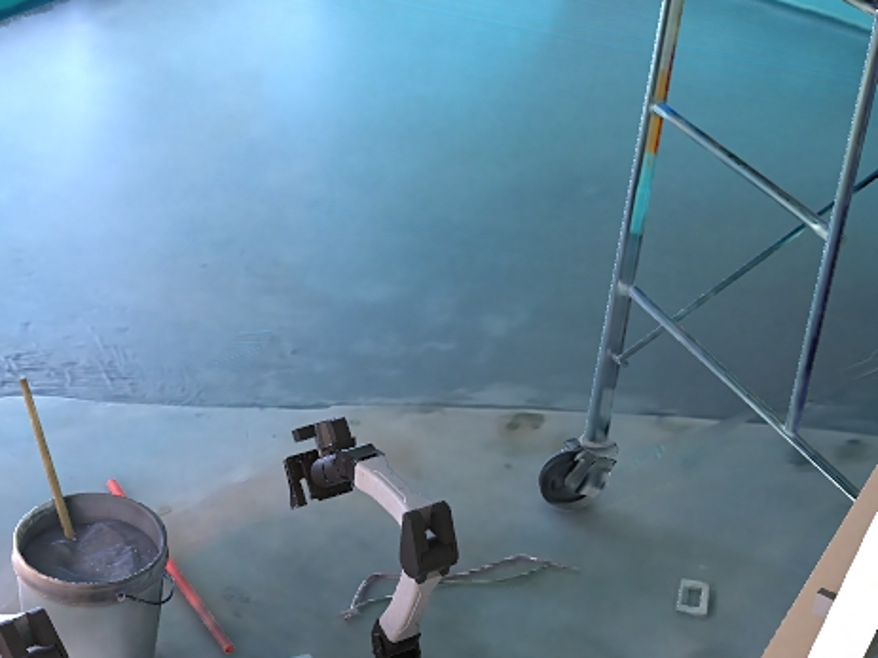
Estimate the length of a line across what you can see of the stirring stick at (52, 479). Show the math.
Physical size ≈ 32.0 cm
Opposite edges: (23, 379), (70, 538)
Apparent size = √((70 - 23)² + (538 - 379)²) = 166 px
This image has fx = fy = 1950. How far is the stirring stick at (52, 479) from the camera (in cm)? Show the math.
Depth = focal length · physical size / apparent size = 1950 · 32.0 / 166 = 375.9 cm
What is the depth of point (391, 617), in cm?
371.2
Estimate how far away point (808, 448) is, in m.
3.577
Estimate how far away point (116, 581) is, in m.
3.578
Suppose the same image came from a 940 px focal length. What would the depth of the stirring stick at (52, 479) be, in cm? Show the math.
Depth = focal length · physical size / apparent size = 940 · 32.0 / 166 = 181.2 cm
